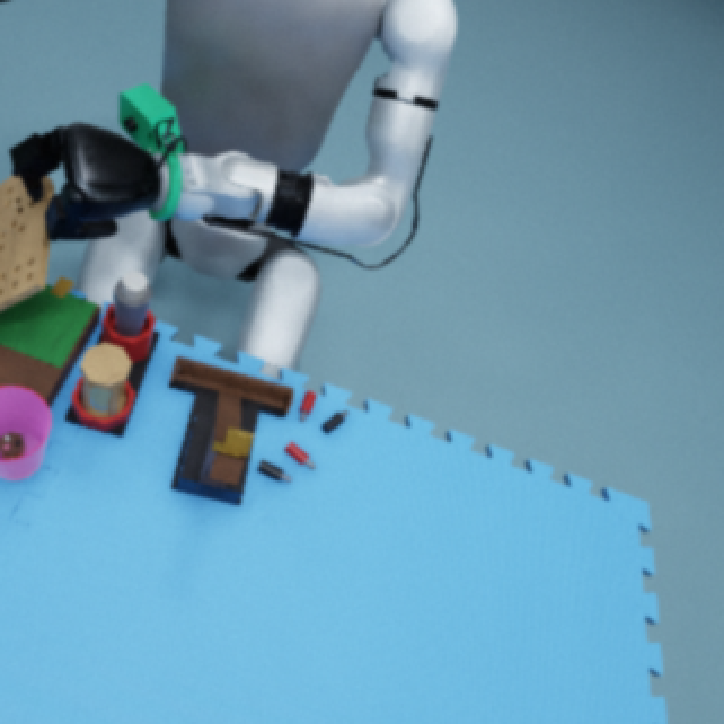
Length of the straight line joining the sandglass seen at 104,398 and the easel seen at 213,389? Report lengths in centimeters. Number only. 13
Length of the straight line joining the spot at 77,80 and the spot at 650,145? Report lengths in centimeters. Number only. 169
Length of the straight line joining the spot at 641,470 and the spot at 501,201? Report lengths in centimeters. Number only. 74
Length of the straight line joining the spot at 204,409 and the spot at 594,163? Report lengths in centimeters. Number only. 161
